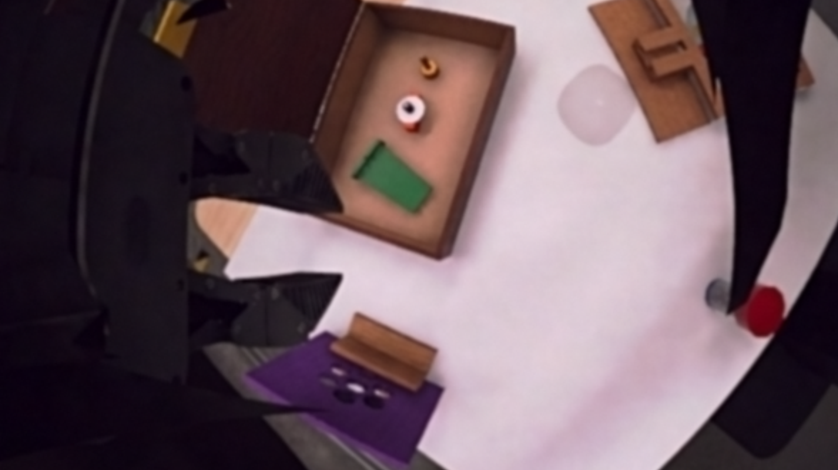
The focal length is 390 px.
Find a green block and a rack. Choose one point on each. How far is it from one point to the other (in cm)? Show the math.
Green block: pixel (372, 171), depth ≈ 32.5 cm
Rack: pixel (368, 341), depth ≈ 34.6 cm
Gap across the image ≈ 15.2 cm
Depth gap = 34.6 - 32.5 = 2.1 cm
Distance = sqrt(gap across the image^2 + depth gap^2) = sqrt(15.2^2 + 2.1^2) = 15.3 cm
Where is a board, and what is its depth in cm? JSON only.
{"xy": [281, 380], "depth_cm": 24.3}
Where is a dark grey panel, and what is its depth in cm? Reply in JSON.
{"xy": [818, 7], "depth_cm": 24.2}
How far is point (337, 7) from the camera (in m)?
0.266
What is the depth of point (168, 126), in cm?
6.6
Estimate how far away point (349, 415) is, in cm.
24.1
